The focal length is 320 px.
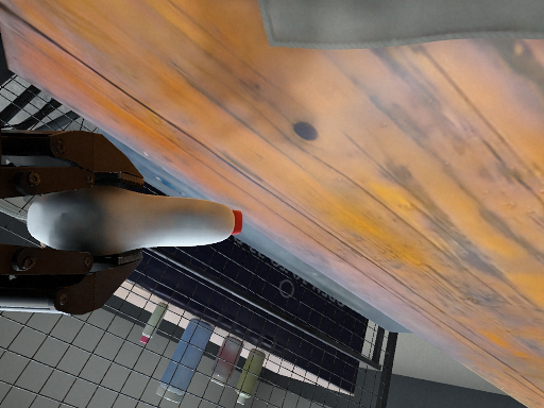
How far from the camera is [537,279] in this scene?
0.826ft

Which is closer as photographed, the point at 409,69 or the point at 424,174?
the point at 409,69

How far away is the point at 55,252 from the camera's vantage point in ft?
0.336

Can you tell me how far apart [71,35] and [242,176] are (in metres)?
0.155

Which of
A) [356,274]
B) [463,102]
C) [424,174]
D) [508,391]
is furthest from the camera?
[508,391]

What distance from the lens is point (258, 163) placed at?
258mm

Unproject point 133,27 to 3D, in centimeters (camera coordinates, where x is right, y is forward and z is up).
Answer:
(-8.2, 19.2, 10.5)

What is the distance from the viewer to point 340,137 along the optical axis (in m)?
0.204

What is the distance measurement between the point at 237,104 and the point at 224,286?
845 mm

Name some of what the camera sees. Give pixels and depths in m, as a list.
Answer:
- black wire mesh fence (386, 374): 1.306 m

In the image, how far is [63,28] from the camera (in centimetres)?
21.4

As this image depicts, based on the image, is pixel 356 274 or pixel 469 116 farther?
pixel 356 274

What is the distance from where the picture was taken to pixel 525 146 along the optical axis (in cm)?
16.4

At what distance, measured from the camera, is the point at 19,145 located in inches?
3.94

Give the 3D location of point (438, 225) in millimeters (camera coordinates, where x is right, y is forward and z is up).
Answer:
(124, 241, -16)

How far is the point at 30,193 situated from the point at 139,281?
948 millimetres

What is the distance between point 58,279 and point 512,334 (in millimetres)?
421

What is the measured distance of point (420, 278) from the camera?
319 millimetres
